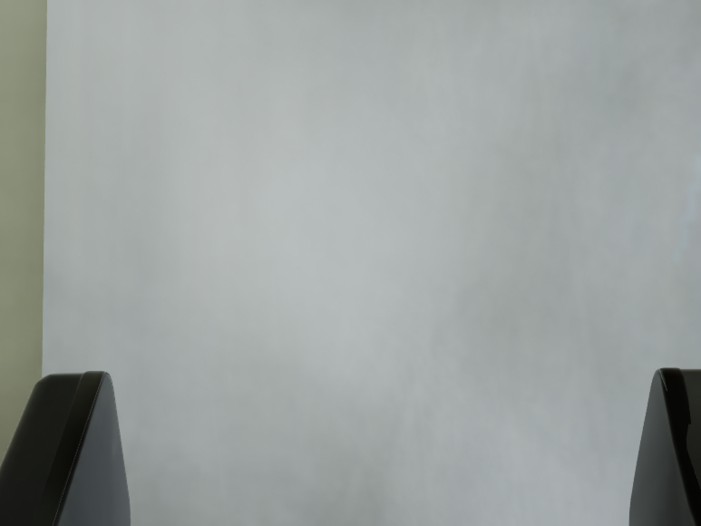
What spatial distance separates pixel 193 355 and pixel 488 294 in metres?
0.260

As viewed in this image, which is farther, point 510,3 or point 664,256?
point 510,3

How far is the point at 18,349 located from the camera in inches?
36.18

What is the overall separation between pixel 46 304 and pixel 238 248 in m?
0.321

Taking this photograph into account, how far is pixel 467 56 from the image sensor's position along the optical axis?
15.30 inches

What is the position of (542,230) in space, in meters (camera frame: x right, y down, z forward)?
(0.070, -0.012, 0.363)

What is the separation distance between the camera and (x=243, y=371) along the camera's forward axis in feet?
1.804

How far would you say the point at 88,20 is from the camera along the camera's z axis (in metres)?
0.697

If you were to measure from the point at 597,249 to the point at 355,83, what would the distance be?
15.5cm

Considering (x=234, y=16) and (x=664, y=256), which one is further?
(x=234, y=16)

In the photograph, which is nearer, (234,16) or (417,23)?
(417,23)

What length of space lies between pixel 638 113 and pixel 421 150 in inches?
4.38

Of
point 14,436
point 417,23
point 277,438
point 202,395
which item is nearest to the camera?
point 14,436

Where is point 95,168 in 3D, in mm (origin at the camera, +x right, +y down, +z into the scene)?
(-181, -67, 703)

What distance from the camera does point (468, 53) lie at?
1.273 feet

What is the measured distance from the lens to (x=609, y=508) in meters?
0.347

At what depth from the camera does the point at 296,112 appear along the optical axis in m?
0.490

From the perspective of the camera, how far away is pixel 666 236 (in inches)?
12.59

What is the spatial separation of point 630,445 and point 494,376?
0.218ft

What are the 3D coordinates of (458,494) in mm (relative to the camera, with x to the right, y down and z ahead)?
(44, 95, 411)

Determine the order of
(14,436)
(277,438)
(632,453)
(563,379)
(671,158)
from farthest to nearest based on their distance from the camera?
(277,438)
(563,379)
(632,453)
(671,158)
(14,436)

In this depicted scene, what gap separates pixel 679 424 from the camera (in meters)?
0.082

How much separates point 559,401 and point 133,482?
1.328ft
